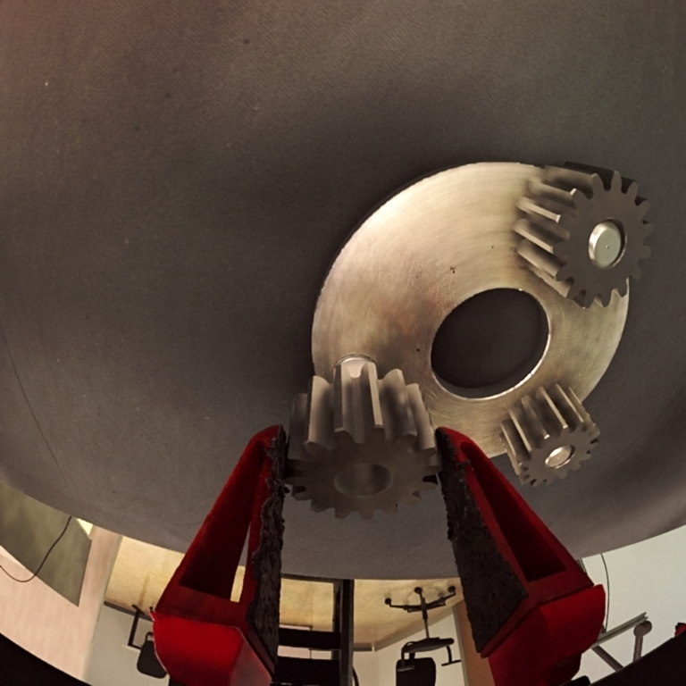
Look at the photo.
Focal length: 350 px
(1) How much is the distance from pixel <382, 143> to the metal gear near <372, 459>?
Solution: Roughly 90mm.
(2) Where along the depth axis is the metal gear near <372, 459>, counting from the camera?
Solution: Roughly 81mm.
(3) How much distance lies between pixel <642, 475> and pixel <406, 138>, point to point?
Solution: Roughly 320mm.
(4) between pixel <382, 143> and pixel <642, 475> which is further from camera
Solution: Pixel <642, 475>.
